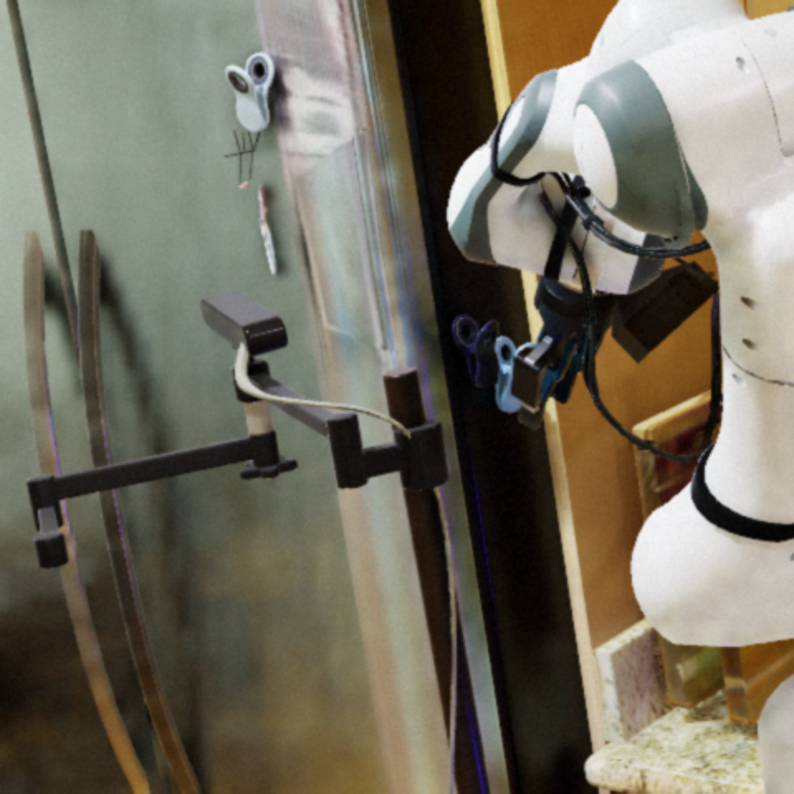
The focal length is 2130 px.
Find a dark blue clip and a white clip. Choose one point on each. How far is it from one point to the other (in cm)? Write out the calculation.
Dark blue clip: at (478, 368), depth ≈ 200.8 cm
White clip: at (253, 118), depth ≈ 197.0 cm
Gap across the image ≈ 30.9 cm
Depth gap = 200.8 - 197.0 = 3.8 cm
Straight-line distance = √(gap across the image² + depth gap²) = √(30.9² + 3.8²) = 31.1 cm
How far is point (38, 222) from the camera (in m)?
2.23
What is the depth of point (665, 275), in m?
1.88
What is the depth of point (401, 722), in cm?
210.6
